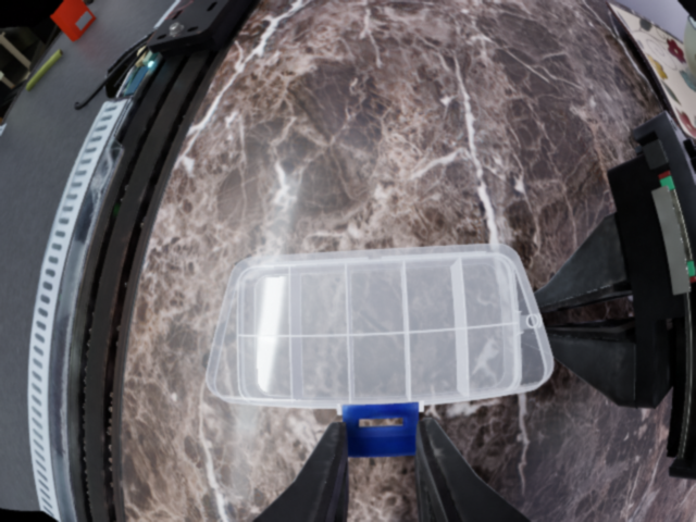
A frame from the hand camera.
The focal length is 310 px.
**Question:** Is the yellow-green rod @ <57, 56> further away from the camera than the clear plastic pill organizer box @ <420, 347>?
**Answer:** yes

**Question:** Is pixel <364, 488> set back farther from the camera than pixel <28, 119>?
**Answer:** no

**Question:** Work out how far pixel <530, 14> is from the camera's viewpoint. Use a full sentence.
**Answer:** The z-distance from the camera to pixel <530, 14> is 199 millimetres.

